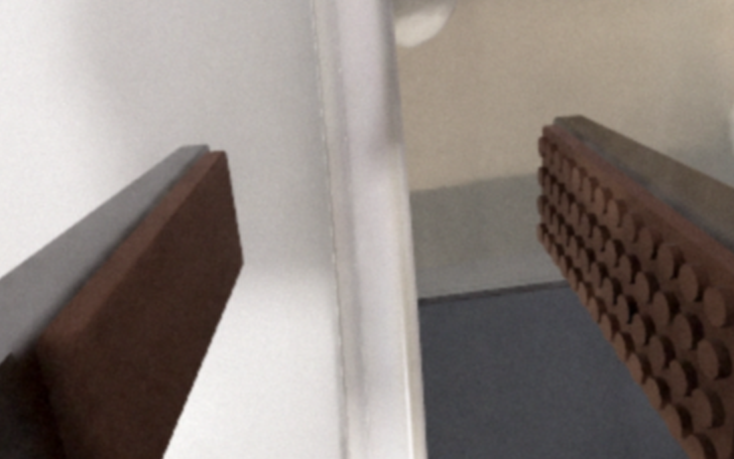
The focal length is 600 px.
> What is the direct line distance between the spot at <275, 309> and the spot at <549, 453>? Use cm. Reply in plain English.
The direct distance between the spot at <275, 309> and the spot at <549, 453> works out to 10.3 cm.
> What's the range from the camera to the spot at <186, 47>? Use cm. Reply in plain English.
The estimated depth of the spot at <186, 47> from the camera is 18.5 cm.
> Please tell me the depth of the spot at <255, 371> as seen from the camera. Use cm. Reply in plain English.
Along the camera's viewing axis, the spot at <255, 371> is 19.2 cm out.
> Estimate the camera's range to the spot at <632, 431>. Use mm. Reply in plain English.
From where the picture was taken, the spot at <632, 431> is about 198 mm away.
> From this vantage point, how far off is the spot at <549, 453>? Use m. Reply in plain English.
Along the camera's viewing axis, the spot at <549, 453> is 0.205 m out.
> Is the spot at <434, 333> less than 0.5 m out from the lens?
Yes.
